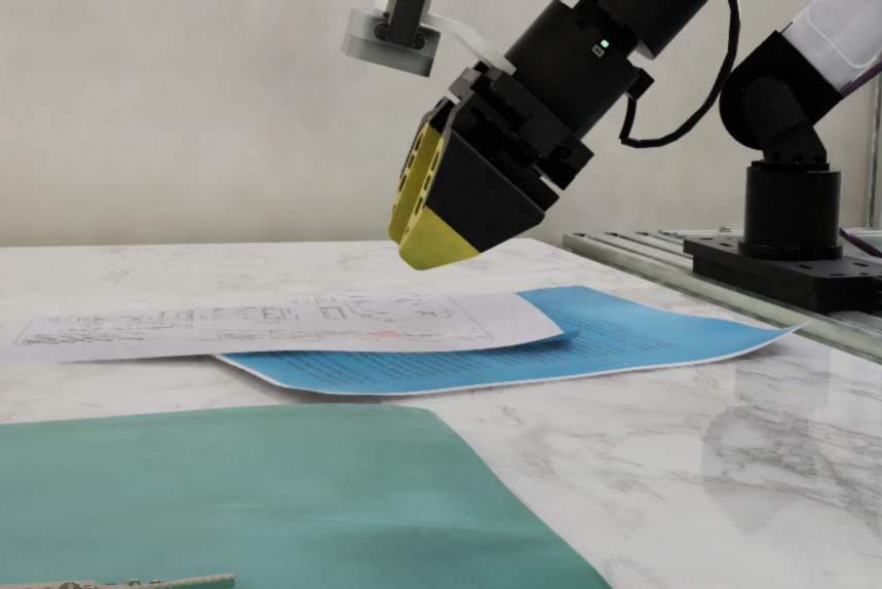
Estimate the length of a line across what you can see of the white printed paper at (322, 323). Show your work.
True size ≈ 29.7 cm
Edges: (8, 332), (548, 317)
Size in pixels = √((548 - 8)² + (332 - 317)²) = 540 px
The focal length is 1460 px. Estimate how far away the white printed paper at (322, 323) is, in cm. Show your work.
Distance = focal length × true size / size in pixels = 1460 × 29.7 / 540 = 80.3 cm
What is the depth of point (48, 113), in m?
1.175
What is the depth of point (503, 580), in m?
0.411
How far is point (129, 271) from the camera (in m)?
1.015
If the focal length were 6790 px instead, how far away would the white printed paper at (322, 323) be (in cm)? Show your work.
Distance = focal length × true size / size in pixels = 6790 × 29.7 / 540 = 373.4 cm
